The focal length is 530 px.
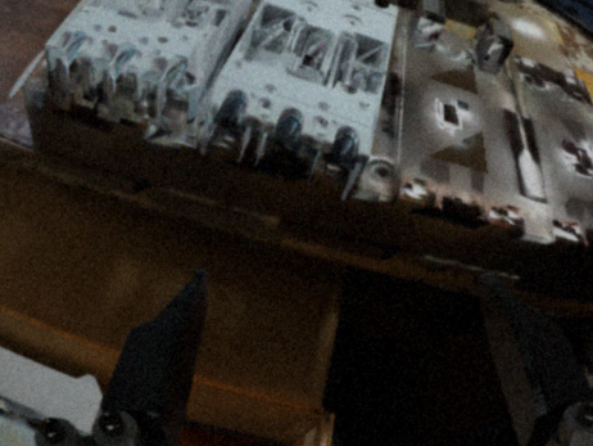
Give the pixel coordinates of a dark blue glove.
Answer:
[575, 1]

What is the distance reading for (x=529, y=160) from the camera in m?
0.304

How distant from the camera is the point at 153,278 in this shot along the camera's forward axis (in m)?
0.352

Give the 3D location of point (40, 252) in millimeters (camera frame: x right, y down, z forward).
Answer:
(-178, 26, 344)

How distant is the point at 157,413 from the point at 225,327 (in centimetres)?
24.9

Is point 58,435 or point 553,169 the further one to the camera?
point 553,169

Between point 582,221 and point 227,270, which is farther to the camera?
point 227,270

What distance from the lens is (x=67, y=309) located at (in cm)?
34.9

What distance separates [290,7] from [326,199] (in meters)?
0.108

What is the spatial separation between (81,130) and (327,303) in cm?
19.7

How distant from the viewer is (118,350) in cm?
35.2

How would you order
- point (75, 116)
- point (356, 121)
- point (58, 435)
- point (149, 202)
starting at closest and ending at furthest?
point (58, 435)
point (356, 121)
point (75, 116)
point (149, 202)

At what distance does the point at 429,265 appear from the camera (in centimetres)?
30.3

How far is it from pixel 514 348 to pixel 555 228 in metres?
0.176

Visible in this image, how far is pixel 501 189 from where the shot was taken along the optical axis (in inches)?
11.13

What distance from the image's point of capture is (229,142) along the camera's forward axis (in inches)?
10.19

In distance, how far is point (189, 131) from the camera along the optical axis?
242mm

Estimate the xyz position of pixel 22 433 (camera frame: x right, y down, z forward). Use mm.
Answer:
(-204, 164, 345)
